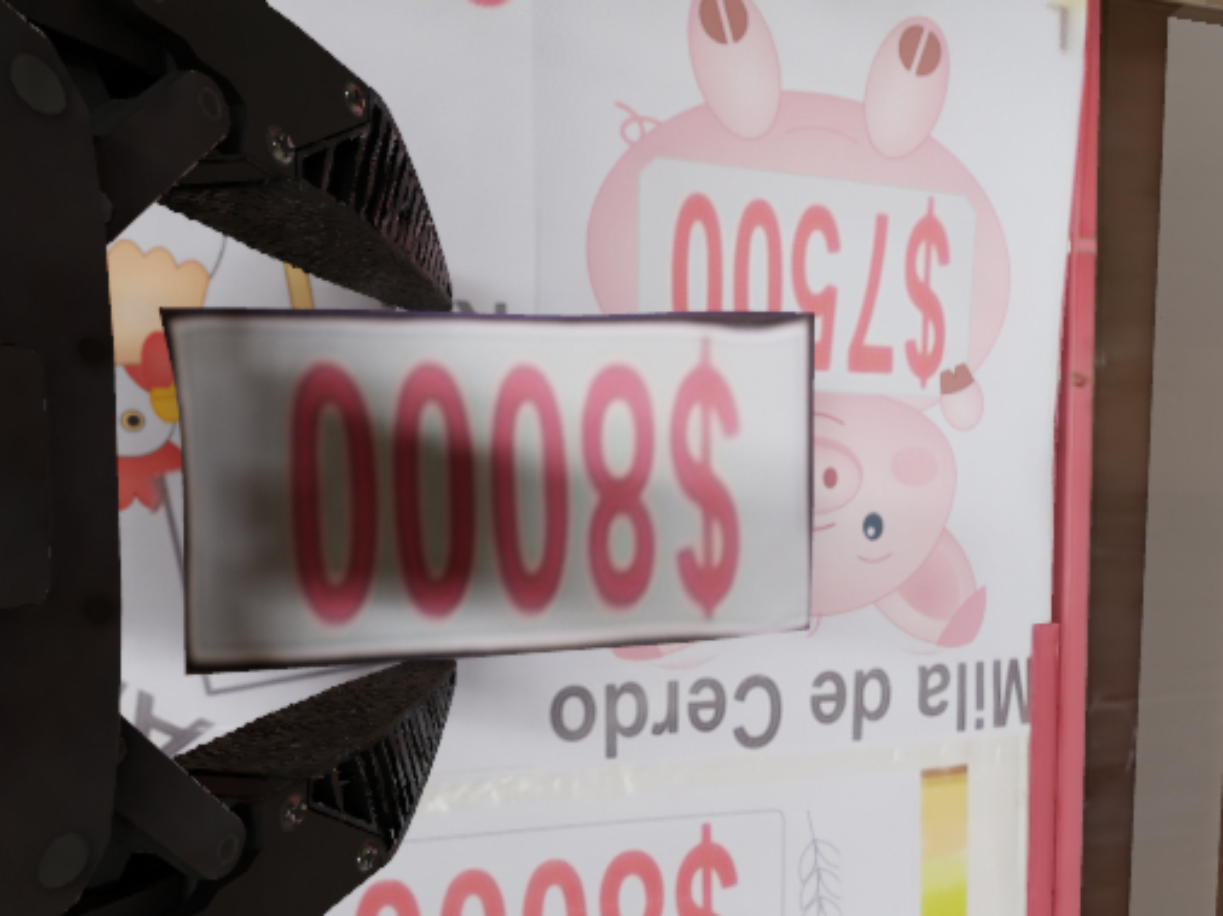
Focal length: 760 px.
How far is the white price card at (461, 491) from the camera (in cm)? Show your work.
True size ~ 15.2 cm
Edge pixels: (184, 491), (813, 491)
Size in pixels = 813 - 184 = 629 px
Depth = focal length * true size / size in pixels = 760 * 15.2 / 629 = 18.4 cm
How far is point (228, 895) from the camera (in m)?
0.105
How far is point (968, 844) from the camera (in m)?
0.321
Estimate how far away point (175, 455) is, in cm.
24.1
